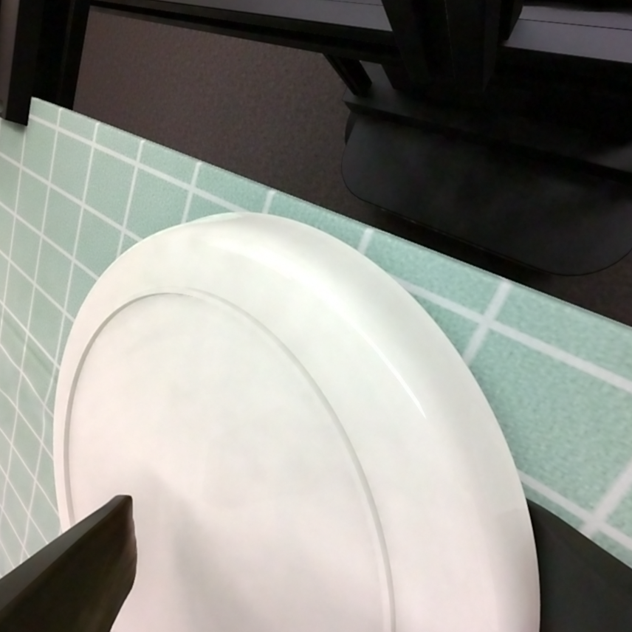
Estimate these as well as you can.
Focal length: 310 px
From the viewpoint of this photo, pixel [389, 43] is 14.4 cm away.
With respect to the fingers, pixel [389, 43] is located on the right.
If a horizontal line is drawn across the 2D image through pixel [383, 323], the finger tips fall below it.
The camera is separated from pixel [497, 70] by 13.4 cm.
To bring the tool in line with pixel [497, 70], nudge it right.
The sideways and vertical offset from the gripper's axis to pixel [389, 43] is 3.4 cm to the right and 17.1 cm up.
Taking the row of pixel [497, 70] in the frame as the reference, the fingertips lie below it.
